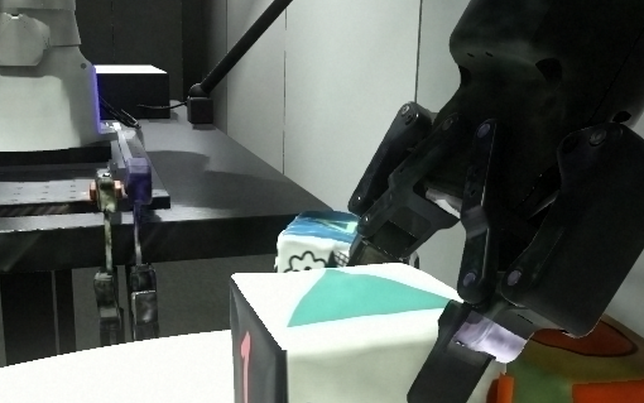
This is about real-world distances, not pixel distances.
Q1. Measure how far the spot at pixel (412,24) and the spot at pixel (168,123) are from each other.
A1. 0.88 m

Q2. distance camera the spot at pixel (620,318)
A2. 1.20 m

Q3. What's the depth of the spot at pixel (159,96) in this frame?
A3. 1.26 m

Q4. How far from the spot at pixel (385,33) is the spot at pixel (154,132)?
A4. 1.07 m

Q5. For this image, determine the depth of the spot at pixel (168,123).
A5. 1.22 m

